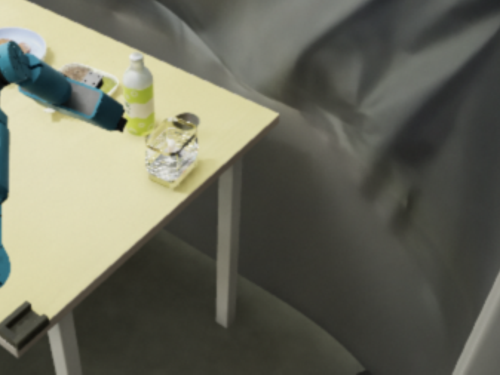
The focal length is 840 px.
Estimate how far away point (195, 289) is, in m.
2.442
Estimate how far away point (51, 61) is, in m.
2.070
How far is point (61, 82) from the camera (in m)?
1.224
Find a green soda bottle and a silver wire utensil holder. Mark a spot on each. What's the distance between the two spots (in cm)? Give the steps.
Green soda bottle: pixel (140, 95), depth ≈ 175.8 cm
Silver wire utensil holder: pixel (155, 174), depth ≈ 174.0 cm
Difference in the image plane ≈ 16.6 cm
Depth difference = 175.8 - 174.0 = 1.8 cm
Distance = sqrt(difference in the image plane^2 + depth difference^2) = sqrt(16.6^2 + 1.8^2) = 16.7 cm
